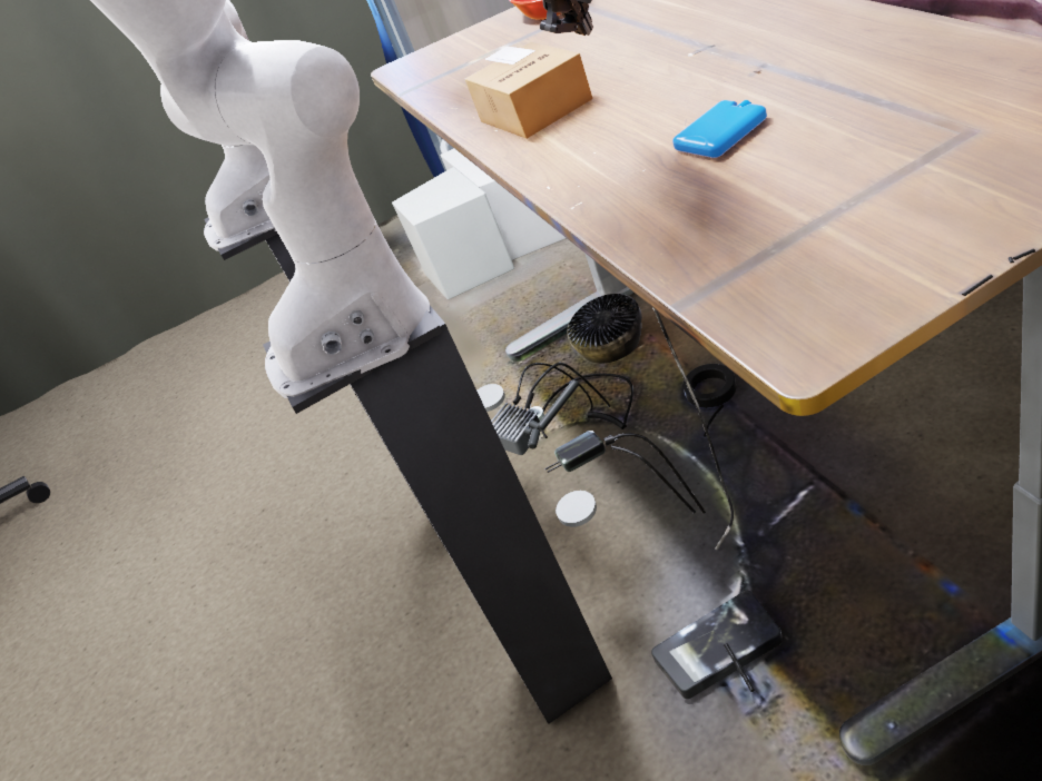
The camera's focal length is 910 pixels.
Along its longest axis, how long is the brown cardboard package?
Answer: ~0.22 metres
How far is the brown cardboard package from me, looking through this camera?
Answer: ~1.50 metres
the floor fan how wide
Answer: ~0.20 metres
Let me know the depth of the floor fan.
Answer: ~2.36 metres
